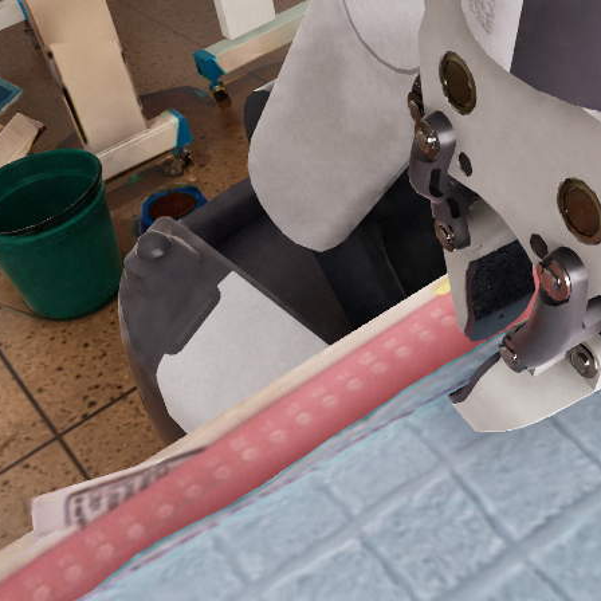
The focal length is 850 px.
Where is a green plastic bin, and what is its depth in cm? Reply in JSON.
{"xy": [40, 252], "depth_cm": 137.9}
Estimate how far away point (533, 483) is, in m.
0.224
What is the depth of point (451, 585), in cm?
20.6
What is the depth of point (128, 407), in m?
1.331
